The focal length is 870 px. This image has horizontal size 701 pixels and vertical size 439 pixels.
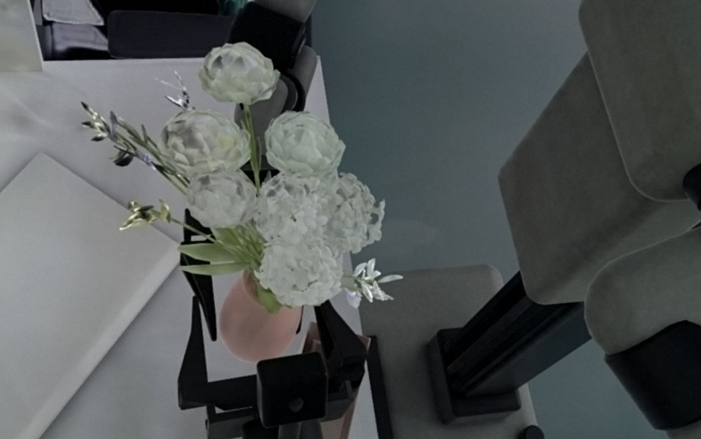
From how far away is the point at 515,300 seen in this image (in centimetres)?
126.9

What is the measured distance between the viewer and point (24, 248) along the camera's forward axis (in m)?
0.982

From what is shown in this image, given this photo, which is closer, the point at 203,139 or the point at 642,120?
the point at 203,139

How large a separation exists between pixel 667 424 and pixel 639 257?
0.114 m

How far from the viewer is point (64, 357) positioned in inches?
37.04

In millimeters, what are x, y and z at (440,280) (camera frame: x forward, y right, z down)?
(1705, 175, 120)

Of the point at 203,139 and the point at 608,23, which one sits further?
the point at 608,23

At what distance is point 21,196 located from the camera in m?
1.007

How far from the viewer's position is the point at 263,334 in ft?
2.162

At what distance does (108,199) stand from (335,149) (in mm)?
583

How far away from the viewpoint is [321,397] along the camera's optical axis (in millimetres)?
542

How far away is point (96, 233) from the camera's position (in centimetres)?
100.5

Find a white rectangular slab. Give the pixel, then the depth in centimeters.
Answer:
(33, 323), 95.0 centimeters

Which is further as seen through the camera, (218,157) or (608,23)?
(608,23)

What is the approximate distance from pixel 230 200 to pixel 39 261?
57.9 centimetres

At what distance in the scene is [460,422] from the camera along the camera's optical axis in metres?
1.571

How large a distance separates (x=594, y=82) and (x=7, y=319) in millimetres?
658

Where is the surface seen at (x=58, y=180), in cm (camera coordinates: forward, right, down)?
(102.4, -34.7, -4.7)
